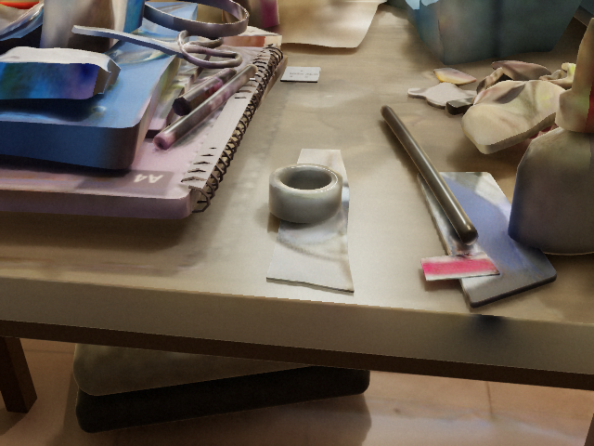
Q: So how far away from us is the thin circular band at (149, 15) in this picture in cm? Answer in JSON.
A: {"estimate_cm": 42.6}
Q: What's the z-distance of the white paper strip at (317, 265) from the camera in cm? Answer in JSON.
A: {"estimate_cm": 28.7}
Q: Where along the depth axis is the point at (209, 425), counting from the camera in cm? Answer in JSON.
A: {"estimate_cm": 115.2}
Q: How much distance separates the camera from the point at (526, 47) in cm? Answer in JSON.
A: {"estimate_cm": 53.6}
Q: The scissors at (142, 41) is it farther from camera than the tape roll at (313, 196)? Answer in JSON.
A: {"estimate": true}
